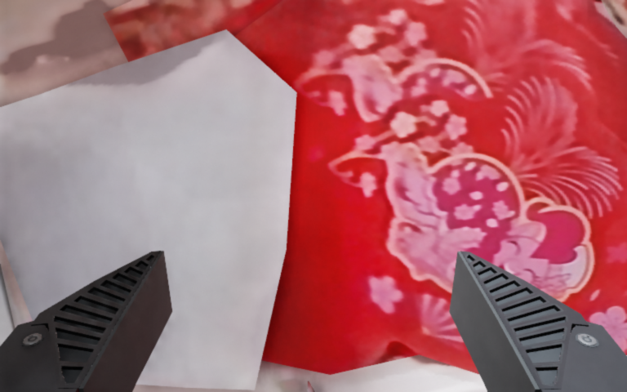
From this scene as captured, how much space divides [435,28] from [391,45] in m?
0.026

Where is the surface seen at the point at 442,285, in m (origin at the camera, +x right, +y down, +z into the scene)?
(0.076, 0.053, 0.272)

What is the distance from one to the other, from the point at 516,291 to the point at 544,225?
5.15 inches

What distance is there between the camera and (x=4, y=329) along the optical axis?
12.21 inches

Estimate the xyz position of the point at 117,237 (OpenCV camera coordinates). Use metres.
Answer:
(-0.127, 0.027, 0.300)

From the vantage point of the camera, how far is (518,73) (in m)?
0.255

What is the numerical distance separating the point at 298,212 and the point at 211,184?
5.5cm

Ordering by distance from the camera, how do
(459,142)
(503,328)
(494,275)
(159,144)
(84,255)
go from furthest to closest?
(84,255), (159,144), (459,142), (494,275), (503,328)

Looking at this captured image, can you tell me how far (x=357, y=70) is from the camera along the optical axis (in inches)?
10.57

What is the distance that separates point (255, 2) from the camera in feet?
0.914

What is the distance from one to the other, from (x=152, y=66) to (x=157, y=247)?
0.370ft

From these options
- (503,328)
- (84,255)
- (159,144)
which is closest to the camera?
(503,328)

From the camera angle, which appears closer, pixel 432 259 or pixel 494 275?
pixel 494 275

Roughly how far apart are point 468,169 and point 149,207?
195 mm

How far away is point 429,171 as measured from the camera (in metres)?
0.266

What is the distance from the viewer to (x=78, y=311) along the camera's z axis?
0.139m

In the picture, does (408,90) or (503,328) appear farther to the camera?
(408,90)

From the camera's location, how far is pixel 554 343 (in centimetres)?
12.5

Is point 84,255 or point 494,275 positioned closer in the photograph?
point 494,275

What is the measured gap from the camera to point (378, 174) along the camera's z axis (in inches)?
10.69

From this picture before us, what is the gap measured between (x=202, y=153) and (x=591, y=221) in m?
0.227

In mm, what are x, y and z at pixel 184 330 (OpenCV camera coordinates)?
(-83, 86, 296)

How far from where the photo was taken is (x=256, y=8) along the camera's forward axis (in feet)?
0.915
